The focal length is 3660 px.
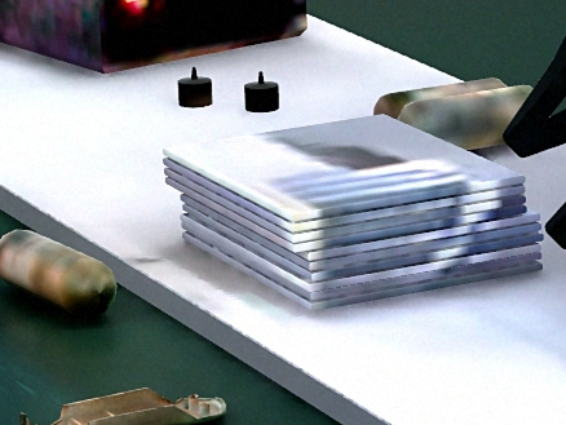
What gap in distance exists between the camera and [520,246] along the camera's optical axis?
1.76 meters

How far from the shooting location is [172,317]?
5.809 feet

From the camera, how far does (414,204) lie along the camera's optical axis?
173.1cm

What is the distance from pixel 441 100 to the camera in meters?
1.98

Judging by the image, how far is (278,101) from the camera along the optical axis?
2.11 metres

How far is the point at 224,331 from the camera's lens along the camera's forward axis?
67.47 inches

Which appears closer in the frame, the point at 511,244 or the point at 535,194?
the point at 511,244

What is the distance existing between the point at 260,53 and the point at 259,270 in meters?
0.50

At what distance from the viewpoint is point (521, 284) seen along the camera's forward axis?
1750 millimetres

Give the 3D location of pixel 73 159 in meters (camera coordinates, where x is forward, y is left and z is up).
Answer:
(2.018, 0.116, 0.029)

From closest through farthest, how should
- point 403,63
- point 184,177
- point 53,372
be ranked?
1. point 53,372
2. point 184,177
3. point 403,63

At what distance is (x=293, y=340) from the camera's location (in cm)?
168.0

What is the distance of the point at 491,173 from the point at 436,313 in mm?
87

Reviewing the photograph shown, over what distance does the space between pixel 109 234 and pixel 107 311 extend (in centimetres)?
9.1

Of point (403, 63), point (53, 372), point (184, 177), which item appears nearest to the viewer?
point (53, 372)

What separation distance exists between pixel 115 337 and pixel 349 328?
121mm

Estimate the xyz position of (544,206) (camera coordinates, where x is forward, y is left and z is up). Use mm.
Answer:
(1885, -135, 3)

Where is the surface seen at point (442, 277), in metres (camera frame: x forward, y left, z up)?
(1.753, -0.076, -0.031)

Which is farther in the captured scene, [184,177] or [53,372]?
[184,177]

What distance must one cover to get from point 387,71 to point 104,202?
0.32 metres

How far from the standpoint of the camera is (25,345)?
1.74 m

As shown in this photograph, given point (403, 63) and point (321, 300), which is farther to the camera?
point (403, 63)

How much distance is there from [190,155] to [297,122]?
0.27m
